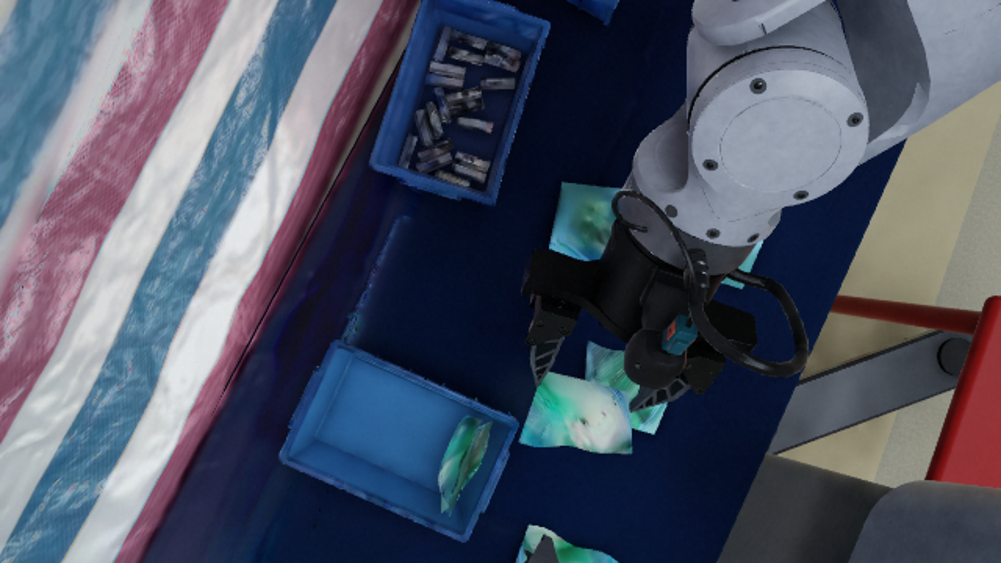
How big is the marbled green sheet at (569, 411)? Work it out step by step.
True span ≈ 6.7 cm
Opposite edges: (530, 408), (630, 417)
Span in pixels = √((630 − 530)² + (417 − 408)²) = 100 px
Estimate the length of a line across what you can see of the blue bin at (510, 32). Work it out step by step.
True span ≈ 9.5 cm
Opposite edges: (397, 76), (520, 114)
Span in pixels = √((520 − 397)² + (114 − 76)²) = 129 px
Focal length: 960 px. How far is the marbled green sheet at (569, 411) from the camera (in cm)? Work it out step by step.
Distance = focal length × true span / span in pixels = 960 × 6.7 / 100 = 64.3 cm
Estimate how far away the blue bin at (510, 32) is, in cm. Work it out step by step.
Distance = focal length × true span / span in pixels = 960 × 9.5 / 129 = 70.7 cm
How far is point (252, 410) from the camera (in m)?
0.733
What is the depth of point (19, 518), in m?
0.546
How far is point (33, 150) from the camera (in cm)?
40.8
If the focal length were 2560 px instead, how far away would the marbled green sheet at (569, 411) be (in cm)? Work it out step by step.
Distance = focal length × true span / span in pixels = 2560 × 6.7 / 100 = 171.5 cm
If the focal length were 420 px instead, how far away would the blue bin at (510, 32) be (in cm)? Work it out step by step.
Distance = focal length × true span / span in pixels = 420 × 9.5 / 129 = 30.9 cm
